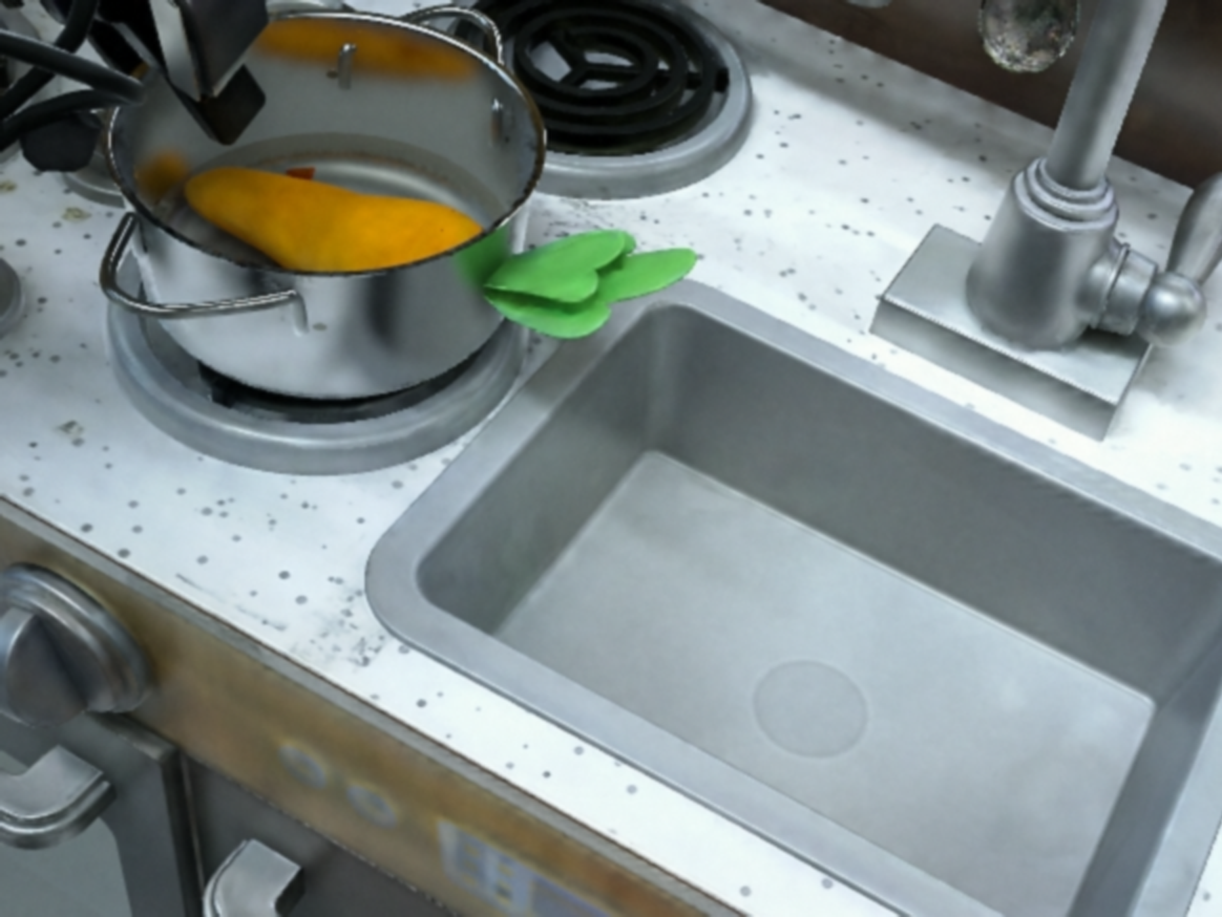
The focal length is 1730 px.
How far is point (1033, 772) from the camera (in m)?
0.577
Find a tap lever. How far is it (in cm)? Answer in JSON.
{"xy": [1198, 253], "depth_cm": 58.6}
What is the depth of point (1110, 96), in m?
0.534
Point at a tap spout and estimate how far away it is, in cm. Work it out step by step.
Location: (1089, 92)
Edge pixels: (1073, 78), (1130, 99)
Apparent size = √((1130 − 1073)² + (99 − 78)²) = 61 px
True size ≈ 1.9 cm
Depth = focal length × true size ÷ apparent size = 1730 × 1.9 ÷ 61 = 53.9 cm
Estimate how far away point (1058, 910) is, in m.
0.543
